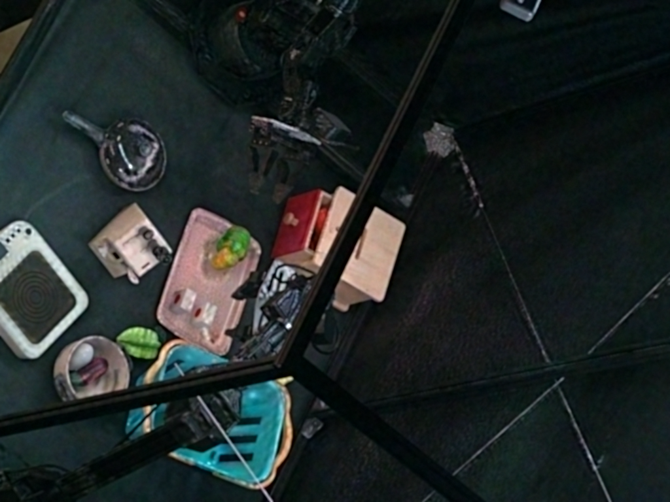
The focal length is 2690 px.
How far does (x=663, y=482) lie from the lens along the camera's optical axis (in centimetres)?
365.4

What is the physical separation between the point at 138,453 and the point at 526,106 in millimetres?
1052

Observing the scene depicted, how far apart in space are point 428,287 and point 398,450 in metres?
1.540

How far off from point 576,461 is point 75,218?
95.5cm

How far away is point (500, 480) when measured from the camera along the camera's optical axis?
3.964 metres

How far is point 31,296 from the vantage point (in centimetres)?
418.8

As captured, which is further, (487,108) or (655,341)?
(487,108)

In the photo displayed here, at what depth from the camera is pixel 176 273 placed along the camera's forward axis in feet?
14.421

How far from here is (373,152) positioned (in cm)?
469.0

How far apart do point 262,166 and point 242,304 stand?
28.9 centimetres

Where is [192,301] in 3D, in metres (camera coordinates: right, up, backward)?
(-0.232, -0.082, -4.358)

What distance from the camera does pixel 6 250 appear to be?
417.6 cm

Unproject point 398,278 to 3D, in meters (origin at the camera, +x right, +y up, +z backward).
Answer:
(0.108, -0.047, -4.609)

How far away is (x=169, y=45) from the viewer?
446.6 cm

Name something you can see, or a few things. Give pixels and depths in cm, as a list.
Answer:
- dark frying pan [93,134]: 430.8 cm
- lidded pan [125,158]: 432.1 cm
- green toy produce [137,341]: 428.3 cm
- purple toy vegetable [84,375]: 422.5 cm

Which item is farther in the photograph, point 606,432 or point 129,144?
point 129,144

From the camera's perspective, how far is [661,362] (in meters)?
3.837

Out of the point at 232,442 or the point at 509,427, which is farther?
the point at 232,442
